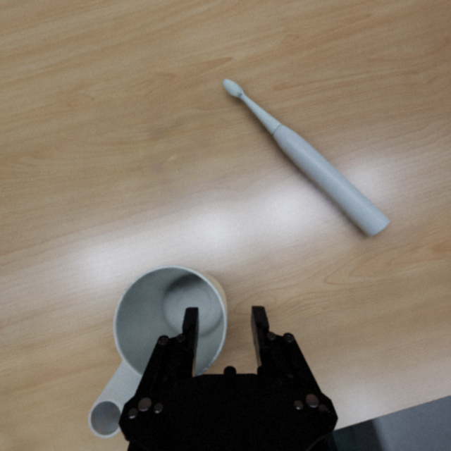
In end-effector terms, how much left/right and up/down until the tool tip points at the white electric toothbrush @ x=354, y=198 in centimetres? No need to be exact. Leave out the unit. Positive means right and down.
[+13, -5]
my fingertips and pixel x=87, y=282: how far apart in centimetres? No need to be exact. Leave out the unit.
17
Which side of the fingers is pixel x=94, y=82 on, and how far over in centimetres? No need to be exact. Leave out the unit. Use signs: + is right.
-15
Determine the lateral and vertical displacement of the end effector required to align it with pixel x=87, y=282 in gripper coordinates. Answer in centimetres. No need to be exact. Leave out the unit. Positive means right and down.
[-14, +4]
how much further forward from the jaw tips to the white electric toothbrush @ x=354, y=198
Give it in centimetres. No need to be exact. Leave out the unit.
10
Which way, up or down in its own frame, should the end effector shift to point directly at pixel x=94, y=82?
up
